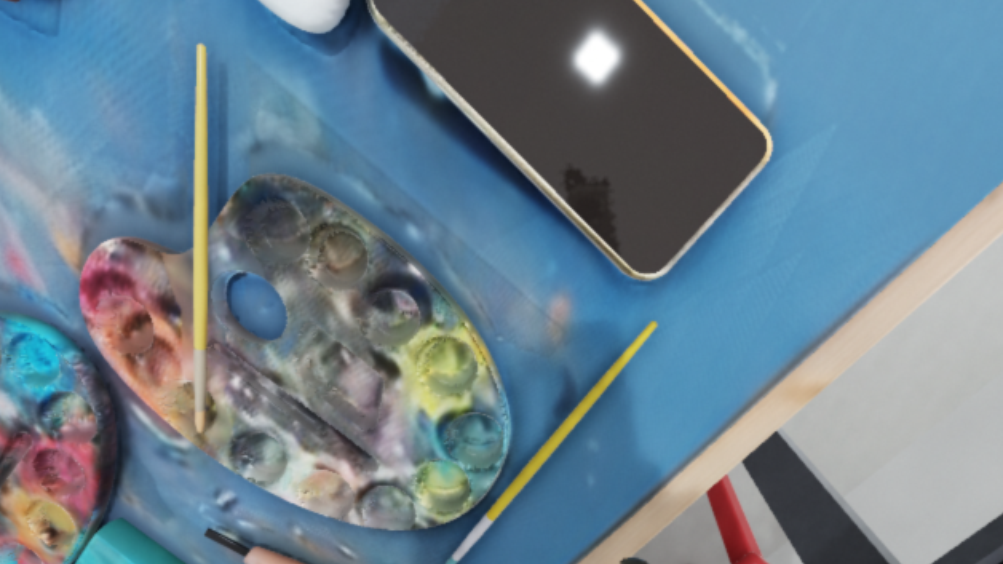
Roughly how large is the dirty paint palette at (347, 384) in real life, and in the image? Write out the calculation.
Real span ~ 17.7 cm
Endpoints: (180, 250), (485, 495)
Span in pixels = sqrt((485 - 180)**2 + (495 - 250)**2) = 391 px
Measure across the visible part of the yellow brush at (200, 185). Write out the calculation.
Real span ~ 17.0 cm
Endpoints: (200, 43), (200, 432)
Span in pixels = 432 - 43 = 389 px
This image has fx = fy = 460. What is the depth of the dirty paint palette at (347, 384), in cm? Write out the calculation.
Distance from the camera = focal length * real span / span in pixels = 460 * 17.7 / 391 = 20.8 cm
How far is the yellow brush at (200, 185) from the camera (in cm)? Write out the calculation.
Distance from the camera = focal length * real span / span in pixels = 460 * 17.0 / 389 = 20.1 cm
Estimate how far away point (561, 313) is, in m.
0.21
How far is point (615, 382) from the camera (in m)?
0.21
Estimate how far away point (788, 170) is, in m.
0.18
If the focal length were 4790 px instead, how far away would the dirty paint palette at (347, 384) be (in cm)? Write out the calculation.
Distance from the camera = focal length * real span / span in pixels = 4790 * 17.7 / 391 = 216.8 cm
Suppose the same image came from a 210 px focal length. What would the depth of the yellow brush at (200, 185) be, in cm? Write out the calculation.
Distance from the camera = focal length * real span / span in pixels = 210 * 17.0 / 389 = 9.2 cm
